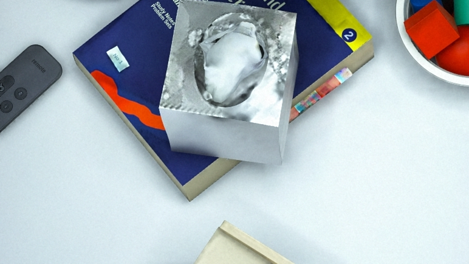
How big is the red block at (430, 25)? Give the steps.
Actual size ≈ 4.5 cm
Edges: (419, 10), (446, 46)
Apparent size = √((446 - 419)² + (46 - 10)²) = 45 px
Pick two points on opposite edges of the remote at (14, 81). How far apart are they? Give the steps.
Actual size ≈ 4.8 cm
Edges: (3, 69), (33, 102)
Apparent size = √((33 - 3)² + (102 - 69)²) = 45 px
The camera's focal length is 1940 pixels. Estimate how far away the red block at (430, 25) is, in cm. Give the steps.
Depth = focal length · actual size / apparent size = 1940 · 4.5 / 45 = 194.0 cm
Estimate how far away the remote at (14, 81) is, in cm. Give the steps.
Depth = focal length · actual size / apparent size = 1940 · 4.8 / 45 = 206.9 cm
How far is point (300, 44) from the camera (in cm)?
193.9
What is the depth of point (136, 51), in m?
1.939
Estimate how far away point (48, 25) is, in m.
1.999
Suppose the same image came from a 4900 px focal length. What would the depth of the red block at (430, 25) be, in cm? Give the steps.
Depth = focal length · actual size / apparent size = 4900 · 4.5 / 45 = 490.0 cm
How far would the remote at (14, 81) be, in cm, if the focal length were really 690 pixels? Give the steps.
Depth = focal length · actual size / apparent size = 690 · 4.8 / 45 = 73.6 cm
